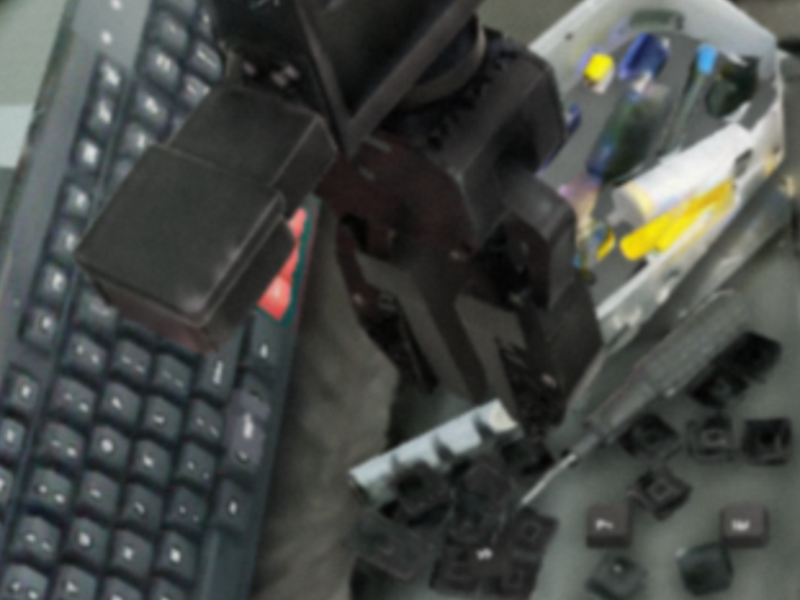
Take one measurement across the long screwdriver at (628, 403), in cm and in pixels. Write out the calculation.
Actual size ≈ 11.7 cm
Opposite edges: (514, 509), (743, 298)
Apparent size = √((743 - 514)² + (509 - 298)²) = 311 px
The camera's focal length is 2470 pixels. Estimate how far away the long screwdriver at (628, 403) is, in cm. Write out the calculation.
Distance from the camera = focal length × actual size / apparent size = 2470 × 11.7 / 311 = 92.9 cm
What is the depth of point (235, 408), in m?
0.91
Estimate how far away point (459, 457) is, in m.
0.90
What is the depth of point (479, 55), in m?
0.76
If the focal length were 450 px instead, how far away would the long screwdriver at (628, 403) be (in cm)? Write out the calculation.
Distance from the camera = focal length × actual size / apparent size = 450 × 11.7 / 311 = 16.9 cm
